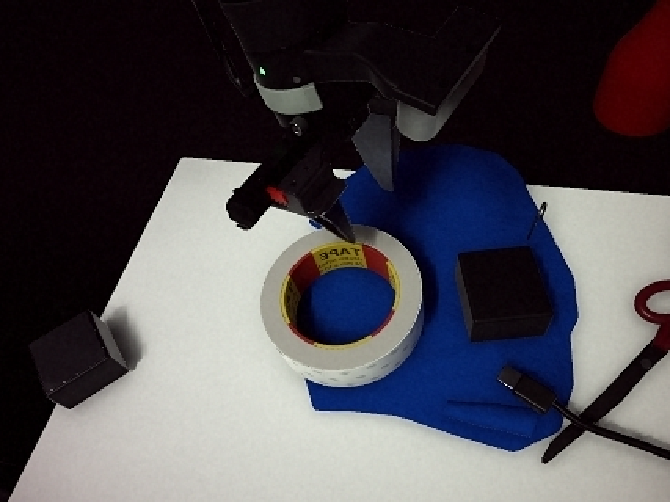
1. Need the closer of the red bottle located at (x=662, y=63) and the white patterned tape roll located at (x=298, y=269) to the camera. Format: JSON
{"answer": "white patterned tape roll"}
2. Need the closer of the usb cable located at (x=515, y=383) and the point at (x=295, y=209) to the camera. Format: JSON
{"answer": "point at (x=295, y=209)"}
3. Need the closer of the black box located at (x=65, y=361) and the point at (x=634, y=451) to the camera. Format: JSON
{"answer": "point at (x=634, y=451)"}
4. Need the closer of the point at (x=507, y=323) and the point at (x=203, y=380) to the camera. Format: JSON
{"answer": "point at (x=507, y=323)"}
